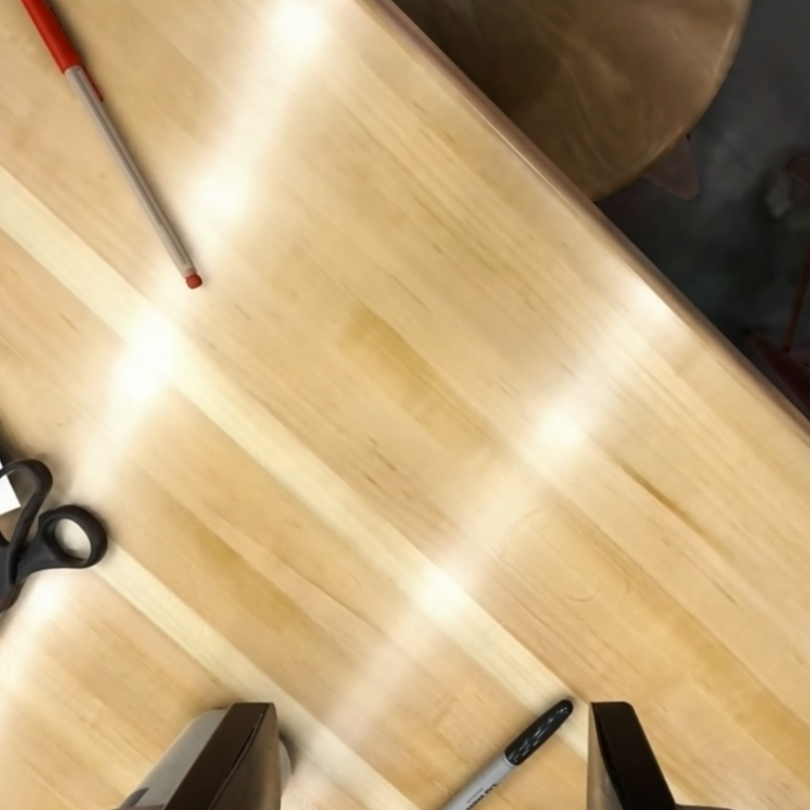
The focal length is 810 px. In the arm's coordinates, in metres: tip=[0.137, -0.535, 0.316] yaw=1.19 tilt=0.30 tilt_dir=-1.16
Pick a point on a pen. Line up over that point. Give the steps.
Pen: pixel (132, 172)
Spot straight below the gripper: (573, 365)
Gap right in the picture ~ -0.206 m
Gap up in the picture ~ 0.081 m
Picture right, in the arm's axes = (cos(yaw), sin(yaw)) = (cos(1.19), sin(1.19)) = (0.372, 0.928)
Picture up, in the arm's axes = (-sin(yaw), cos(yaw)) = (-0.928, 0.372)
Move = gap right * picture right + gap up * picture up = -0.206 * (0.372, 0.928) + 0.081 * (-0.928, 0.372) = (-0.152, -0.161) m
New position = tip + move = (0.137, -0.535) + (-0.152, -0.161) = (-0.015, -0.696) m
Distance to move = sqrt((-0.152)**2 + (-0.161)**2) = 0.221 m
Already lined up (within 0.02 m)? 0.221 >= 0.02, so no
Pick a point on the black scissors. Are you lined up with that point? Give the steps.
Black scissors: pixel (5, 557)
Spot straight below the gripper: (573, 365)
Gap right in the picture ~ -0.315 m
Gap up in the picture ~ -0.126 m
Picture right, in the arm's axes = (cos(yaw), sin(yaw)) = (cos(1.19), sin(1.19)) = (0.372, 0.928)
Picture up, in the arm's axes = (-sin(yaw), cos(yaw)) = (-0.928, 0.372)
Move = gap right * picture right + gap up * picture up = -0.315 * (0.372, 0.928) + (-0.126) * (-0.928, 0.372) = (0.000, -0.339) m
New position = tip + move = (0.137, -0.535) + (0.000, -0.339) = (0.137, -0.874) m
Distance to move = sqrt(0.000**2 + (-0.339)**2) = 0.339 m
Lined up (within 0.02 m)? 0.339 >= 0.02, so no
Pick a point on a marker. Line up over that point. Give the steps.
Marker: pixel (476, 787)
Spot straight below the gripper: (573, 365)
Gap right in the picture ~ -0.040 m
Gap up in the picture ~ -0.242 m
Picture right, in the arm's axes = (cos(yaw), sin(yaw)) = (cos(1.19), sin(1.19)) = (0.372, 0.928)
Picture up, in the arm's axes = (-sin(yaw), cos(yaw)) = (-0.928, 0.372)
Move = gap right * picture right + gap up * picture up = -0.040 * (0.372, 0.928) + (-0.242) * (-0.928, 0.372) = (0.210, -0.127) m
New position = tip + move = (0.137, -0.535) + (0.210, -0.127) = (0.347, -0.662) m
Distance to move = sqrt(0.210**2 + (-0.127)**2) = 0.245 m
Already lined up (within 0.02 m)? 0.245 >= 0.02, so no
